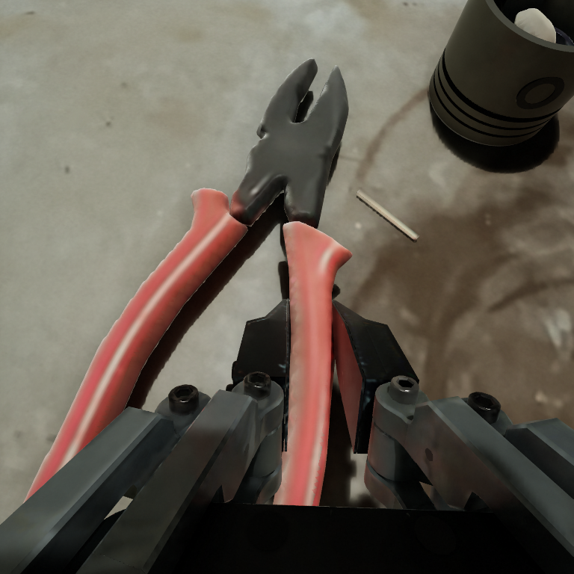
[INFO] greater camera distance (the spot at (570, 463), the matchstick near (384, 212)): matchstick near (384, 212)
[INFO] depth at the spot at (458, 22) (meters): 0.15
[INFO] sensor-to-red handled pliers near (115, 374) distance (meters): 0.12
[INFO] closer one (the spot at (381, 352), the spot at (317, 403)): spot at (381, 352)
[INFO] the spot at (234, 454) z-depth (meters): 0.05
